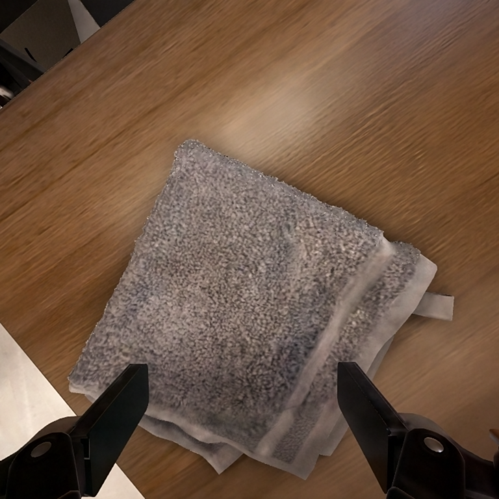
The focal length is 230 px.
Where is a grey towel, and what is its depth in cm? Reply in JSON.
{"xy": [296, 273], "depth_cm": 14.0}
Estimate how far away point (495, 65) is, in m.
0.152
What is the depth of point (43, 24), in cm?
81.5
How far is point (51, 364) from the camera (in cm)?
16.7
